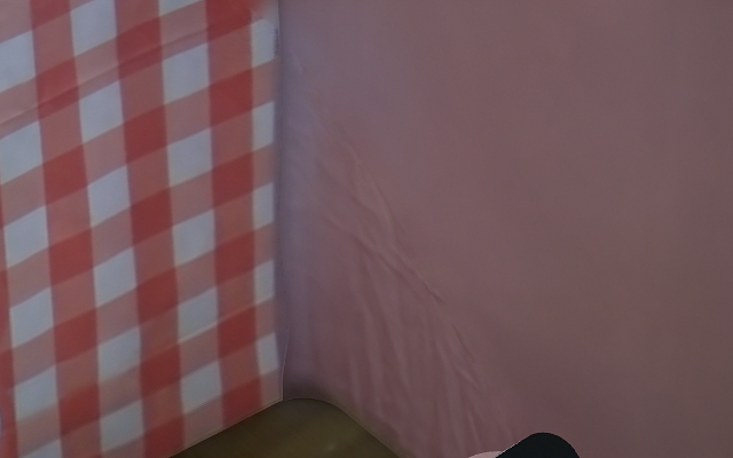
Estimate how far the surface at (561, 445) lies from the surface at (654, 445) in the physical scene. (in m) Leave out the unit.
0.78

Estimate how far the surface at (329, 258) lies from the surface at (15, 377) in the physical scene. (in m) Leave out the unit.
0.28

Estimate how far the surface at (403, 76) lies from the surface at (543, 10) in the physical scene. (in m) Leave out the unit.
0.19

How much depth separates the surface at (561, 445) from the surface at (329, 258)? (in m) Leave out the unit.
0.99

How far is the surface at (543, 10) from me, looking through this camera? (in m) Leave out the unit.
2.09

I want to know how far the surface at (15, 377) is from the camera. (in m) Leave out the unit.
2.30

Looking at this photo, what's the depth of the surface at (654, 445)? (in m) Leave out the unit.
2.19

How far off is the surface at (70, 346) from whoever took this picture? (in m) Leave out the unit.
2.32

